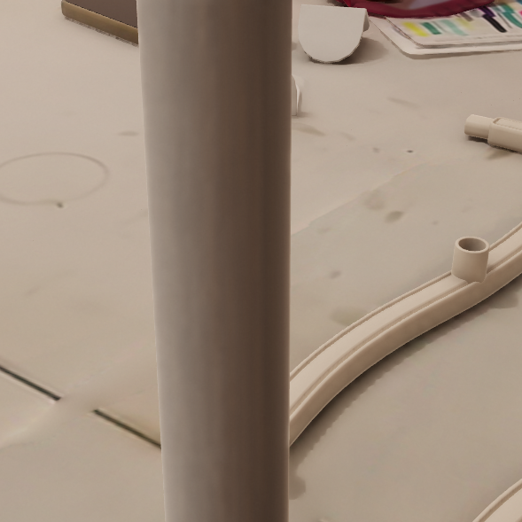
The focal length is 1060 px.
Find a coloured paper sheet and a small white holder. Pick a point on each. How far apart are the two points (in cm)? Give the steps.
Coloured paper sheet: at (497, 29), depth ≈ 73.9 cm
Small white holder: at (331, 31), depth ≈ 69.7 cm
Gap in the image plane ≈ 12.1 cm
Depth gap = 73.9 - 69.7 = 4.2 cm
Distance = √(gap in the image plane² + depth gap²) = √(12.1² + 4.2²) = 12.8 cm
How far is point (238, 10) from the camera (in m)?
0.07
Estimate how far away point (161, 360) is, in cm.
8.3
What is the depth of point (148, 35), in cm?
7.2
